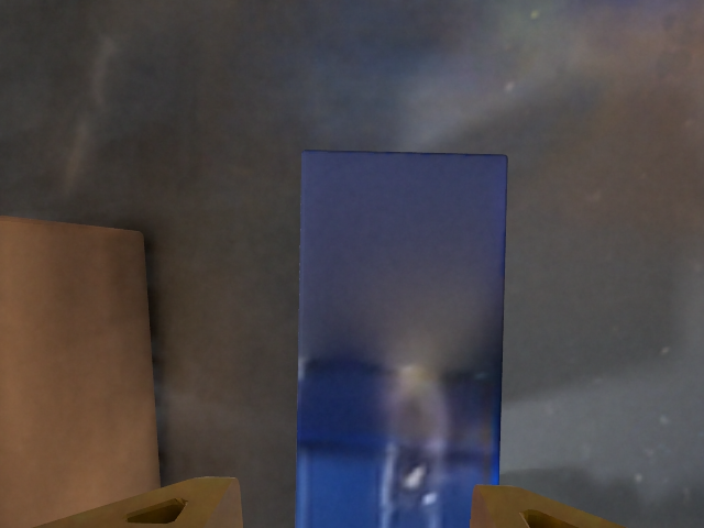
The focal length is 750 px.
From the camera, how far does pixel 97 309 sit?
0.273 metres

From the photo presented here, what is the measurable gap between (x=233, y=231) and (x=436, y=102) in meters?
0.112

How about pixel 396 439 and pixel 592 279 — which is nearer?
pixel 396 439

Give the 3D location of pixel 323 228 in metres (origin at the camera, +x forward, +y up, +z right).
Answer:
(0.181, 0.009, -0.007)

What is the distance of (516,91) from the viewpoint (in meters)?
0.350

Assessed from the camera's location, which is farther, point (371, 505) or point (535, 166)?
point (535, 166)

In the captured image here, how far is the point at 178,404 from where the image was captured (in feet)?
1.161

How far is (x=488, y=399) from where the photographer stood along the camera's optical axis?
0.185 m

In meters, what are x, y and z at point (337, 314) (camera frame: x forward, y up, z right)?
(0.182, -0.012, -0.004)

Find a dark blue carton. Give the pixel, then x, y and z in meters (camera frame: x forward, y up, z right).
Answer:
[413,454], at (0.185, -0.047, 0.015)

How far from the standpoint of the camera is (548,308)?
13.94 inches

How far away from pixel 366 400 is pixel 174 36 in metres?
0.231

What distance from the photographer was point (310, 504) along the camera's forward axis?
7.24 inches

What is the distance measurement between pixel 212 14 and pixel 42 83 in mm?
85

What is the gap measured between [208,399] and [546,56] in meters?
0.225

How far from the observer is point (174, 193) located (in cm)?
35.0

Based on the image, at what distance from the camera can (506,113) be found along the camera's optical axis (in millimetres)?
351
